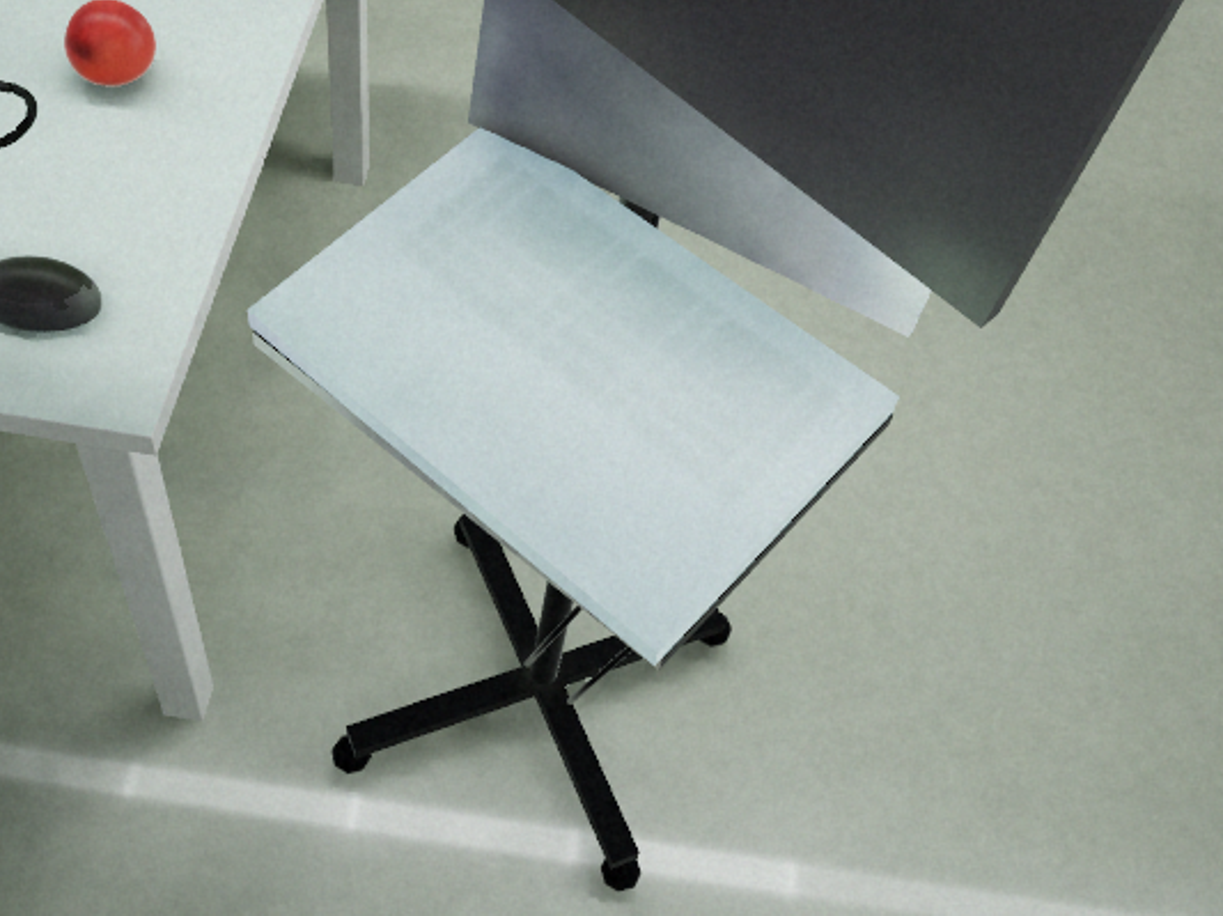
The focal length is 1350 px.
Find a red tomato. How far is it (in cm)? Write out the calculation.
Location: (92, 35)
Opposite edges: (64, 42), (156, 42)
Size in pixels = 156 - 64 = 92 px
Physical size ≈ 7.6 cm
Distance from the camera = focal length × physical size / size in pixels = 1350 × 7.6 / 92 = 111.5 cm
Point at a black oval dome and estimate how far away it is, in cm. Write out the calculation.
Location: (63, 304)
Opposite edges: (35, 254), (35, 330)
Size in pixels = 330 - 254 = 76 px
Physical size ≈ 5.9 cm
Distance from the camera = focal length × physical size / size in pixels = 1350 × 5.9 / 76 = 104.8 cm
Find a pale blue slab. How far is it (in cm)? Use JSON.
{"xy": [620, 469], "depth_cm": 81.8}
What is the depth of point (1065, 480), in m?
2.041
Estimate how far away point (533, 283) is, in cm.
88.9
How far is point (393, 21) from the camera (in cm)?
248.1
